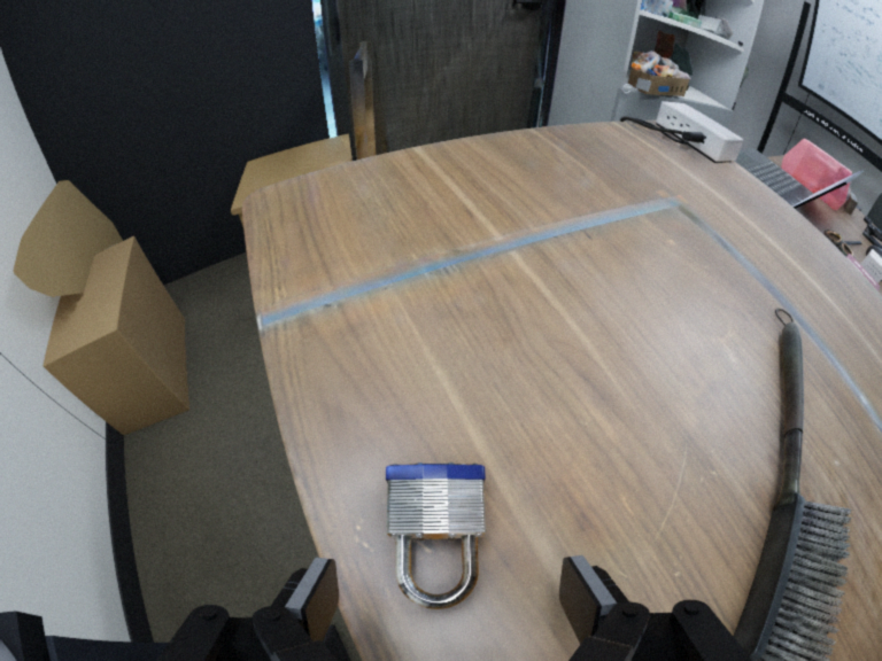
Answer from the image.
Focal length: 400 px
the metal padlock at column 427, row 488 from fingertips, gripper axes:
1.0 cm left, 1.9 cm up, 5.4 cm forward
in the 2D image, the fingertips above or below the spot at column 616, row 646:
above
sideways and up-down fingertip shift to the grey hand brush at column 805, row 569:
21.7 cm right, 5.0 cm down
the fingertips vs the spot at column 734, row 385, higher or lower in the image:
lower
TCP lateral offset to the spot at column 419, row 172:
2.7 cm left
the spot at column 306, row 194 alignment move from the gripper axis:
14.9 cm left, 25.6 cm up
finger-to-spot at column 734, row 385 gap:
25.8 cm
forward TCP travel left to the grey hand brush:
0.6 cm
